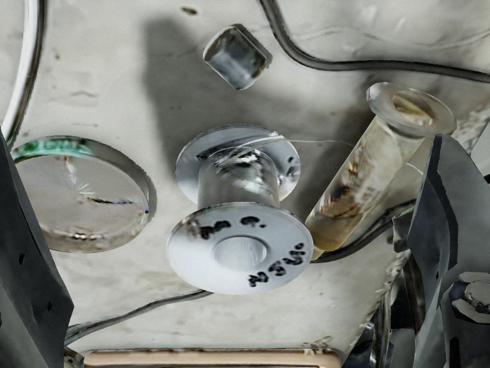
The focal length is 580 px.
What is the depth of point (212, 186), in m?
0.213
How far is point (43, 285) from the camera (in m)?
0.122
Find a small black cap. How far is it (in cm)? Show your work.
Location: (237, 62)
Endpoints: (213, 37), (256, 80)
Size in the image = √((256 - 213)² + (80 - 37)²) = 61 px
Physical size ≈ 2.0 cm
Distance = focal length × physical size / size in the image = 580 × 2.0 / 61 = 19.0 cm
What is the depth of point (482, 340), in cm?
7.7
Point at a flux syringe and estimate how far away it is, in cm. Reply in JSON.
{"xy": [407, 109], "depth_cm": 20.9}
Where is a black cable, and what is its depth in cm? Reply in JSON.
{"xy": [76, 337], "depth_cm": 30.9}
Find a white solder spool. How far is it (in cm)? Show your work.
Location: (271, 245)
Endpoints: (241, 294), (270, 129)
Size in the image = √((270 - 241)² + (294 - 129)²) = 168 px
Physical size ≈ 6.4 cm
Distance = focal length × physical size / size in the image = 580 × 6.4 / 168 = 22.1 cm
